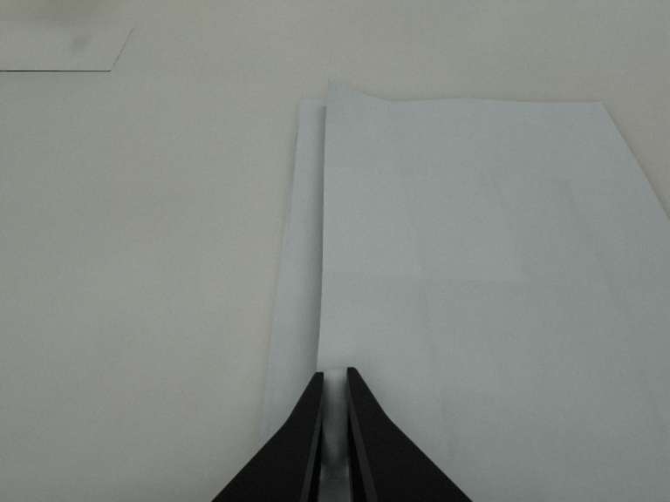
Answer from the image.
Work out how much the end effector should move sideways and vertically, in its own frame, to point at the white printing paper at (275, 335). left 3.1 centimetres, then down 1.0 centimetres
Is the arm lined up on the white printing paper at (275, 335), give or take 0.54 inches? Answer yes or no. no
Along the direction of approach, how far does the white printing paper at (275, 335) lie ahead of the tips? 4.4 centimetres
